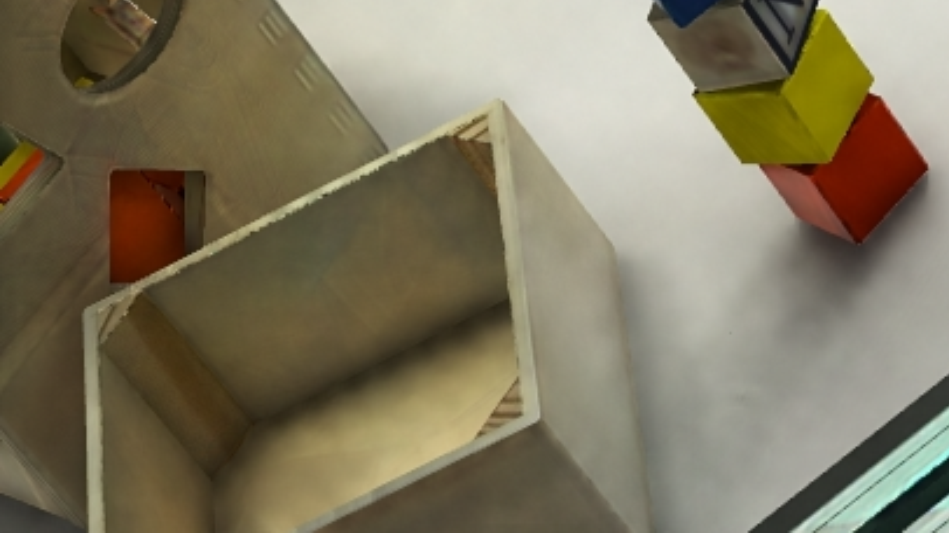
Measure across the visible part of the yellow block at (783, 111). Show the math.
Real size ≈ 4.1 cm
Edge pixels: (730, 147), (861, 61)
Size in pixels = √((861 − 730)² + (147 − 61)²) = 157 px
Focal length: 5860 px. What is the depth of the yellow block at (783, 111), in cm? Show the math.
Depth = focal length × real size ÷ size in pixels = 5860 × 4.1 ÷ 157 = 153.0 cm
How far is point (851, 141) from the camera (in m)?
1.520
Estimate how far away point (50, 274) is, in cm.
158.5
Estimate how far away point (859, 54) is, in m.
1.590
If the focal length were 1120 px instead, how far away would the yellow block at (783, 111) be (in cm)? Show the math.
Depth = focal length × real size ÷ size in pixels = 1120 × 4.1 ÷ 157 = 29.2 cm
